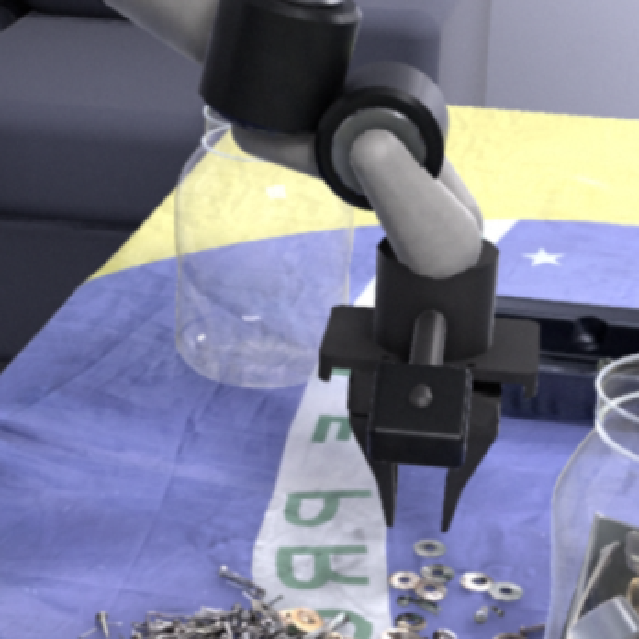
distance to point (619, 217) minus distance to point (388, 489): 51.5 centimetres
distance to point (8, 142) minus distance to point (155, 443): 170.6 centimetres
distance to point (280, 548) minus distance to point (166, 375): -19.2 centimetres
